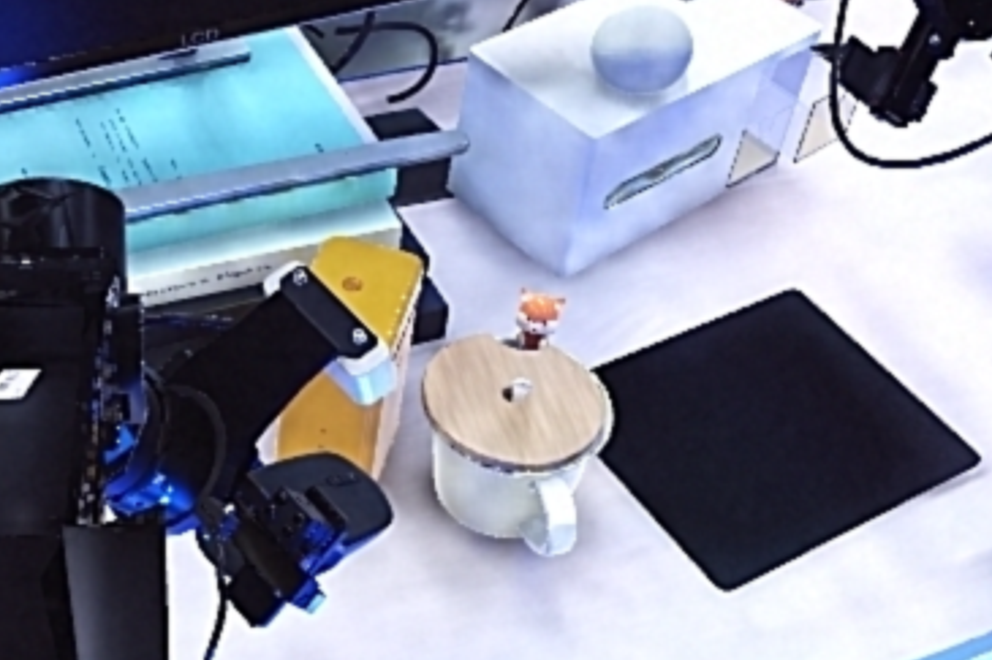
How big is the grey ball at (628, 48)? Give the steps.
True size ≈ 6.4 cm
Edge pixels: (590, 48), (693, 48)
Size in pixels = 693 - 590 = 103 px
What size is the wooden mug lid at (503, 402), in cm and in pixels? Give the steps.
True size ≈ 10.1 cm
Edge pixels: (421, 388), (602, 420)
Size in pixels = √((602 - 421)² + (420 - 388)²) = 184 px
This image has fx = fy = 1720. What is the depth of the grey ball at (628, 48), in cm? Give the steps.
Distance = focal length × true size / size in pixels = 1720 × 6.4 / 103 = 106.9 cm
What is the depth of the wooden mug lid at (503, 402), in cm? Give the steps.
Distance = focal length × true size / size in pixels = 1720 × 10.1 / 184 = 94.4 cm
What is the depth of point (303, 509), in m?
0.716
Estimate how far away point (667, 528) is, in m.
0.994
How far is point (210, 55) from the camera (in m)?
1.097
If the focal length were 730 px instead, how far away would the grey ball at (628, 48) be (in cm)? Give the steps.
Distance = focal length × true size / size in pixels = 730 × 6.4 / 103 = 45.4 cm
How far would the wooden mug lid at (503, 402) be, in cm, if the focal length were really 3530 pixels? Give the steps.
Distance = focal length × true size / size in pixels = 3530 × 10.1 / 184 = 193.8 cm
